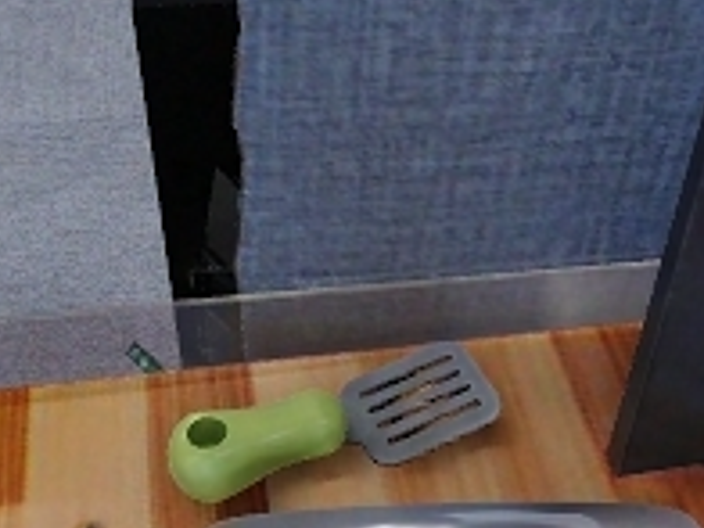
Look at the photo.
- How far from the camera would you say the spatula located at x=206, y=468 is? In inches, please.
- Close to 11.3 inches.
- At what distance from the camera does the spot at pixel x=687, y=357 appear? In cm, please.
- It's 27.3 centimeters away.
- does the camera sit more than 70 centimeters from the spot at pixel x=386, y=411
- no
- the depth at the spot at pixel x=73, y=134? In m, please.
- It's 1.366 meters away.
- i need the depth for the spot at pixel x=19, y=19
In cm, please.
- I'd estimate 157.1 centimeters.
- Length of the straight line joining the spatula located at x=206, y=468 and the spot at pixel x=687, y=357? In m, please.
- I'd say 0.124 meters.
